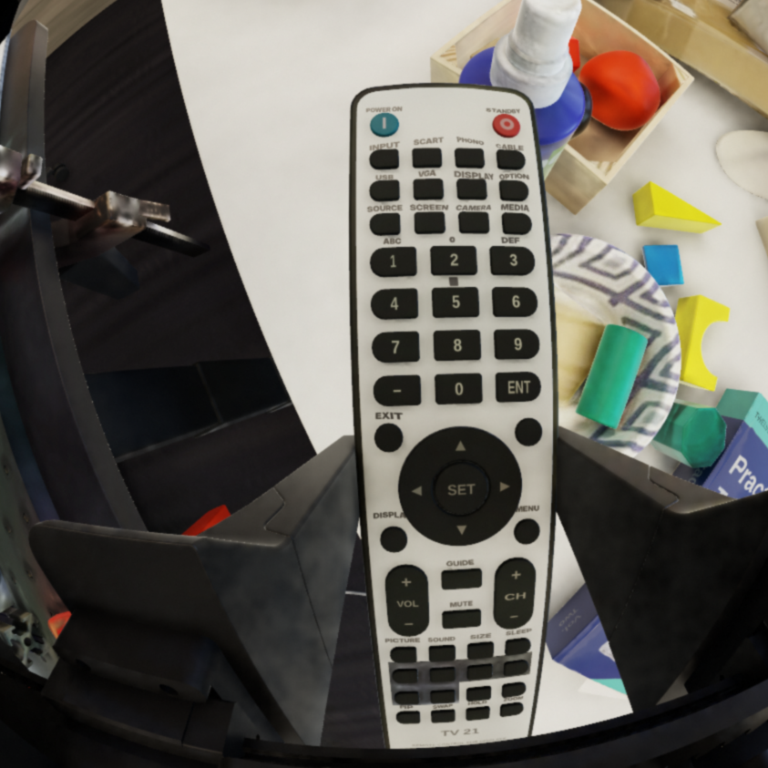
**Question:** How far is the red ball from where the picture was taken?
[A] 10.5 cm
[B] 21.0 cm
**Answer:** B

**Question:** tool tip to the yellow block @ (699, 307), distance please
[A] 23.0 cm
[B] 15.5 cm
**Answer:** A

**Question:** Would you need to slide right to line up with the red ball?
[A] Yes
[B] No
**Answer:** A

**Question:** Is the green block @ (616, 373) to your left, gripper-wise?
[A] Yes
[B] No
**Answer:** B

**Question:** Tell me the distance between the camera and the green block @ (616, 373).
[A] 12.5 cm
[B] 6.6 cm
[C] 23.6 cm
[D] 3.5 cm
**Answer:** C

